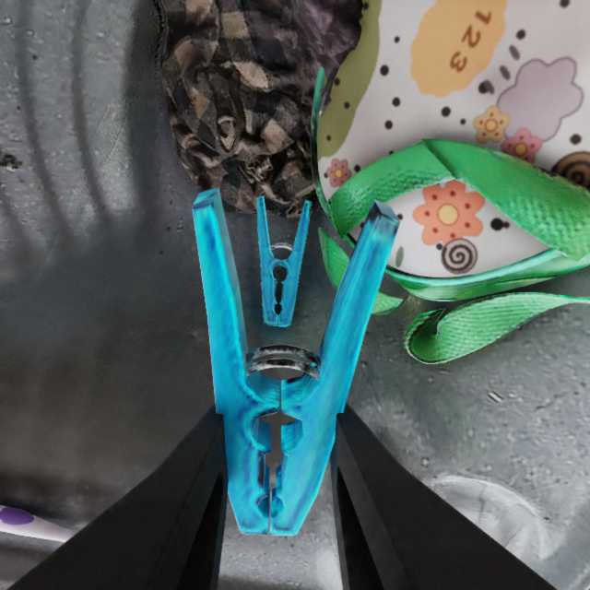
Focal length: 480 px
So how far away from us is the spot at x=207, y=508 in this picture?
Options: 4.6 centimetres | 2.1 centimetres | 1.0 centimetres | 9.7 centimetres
9.7 centimetres
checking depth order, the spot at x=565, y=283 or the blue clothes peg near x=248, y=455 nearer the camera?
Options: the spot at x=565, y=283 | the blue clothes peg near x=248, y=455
the blue clothes peg near x=248, y=455
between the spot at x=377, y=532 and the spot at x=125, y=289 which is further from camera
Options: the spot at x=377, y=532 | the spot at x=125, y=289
the spot at x=125, y=289
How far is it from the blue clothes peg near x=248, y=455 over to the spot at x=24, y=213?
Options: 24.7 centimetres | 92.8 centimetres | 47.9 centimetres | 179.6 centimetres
24.7 centimetres
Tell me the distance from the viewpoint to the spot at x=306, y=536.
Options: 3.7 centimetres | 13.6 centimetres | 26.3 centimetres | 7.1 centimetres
26.3 centimetres
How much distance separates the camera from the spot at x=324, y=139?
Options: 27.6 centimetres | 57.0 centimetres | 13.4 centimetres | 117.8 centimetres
27.6 centimetres
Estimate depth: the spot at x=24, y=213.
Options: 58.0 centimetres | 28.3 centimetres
28.3 centimetres
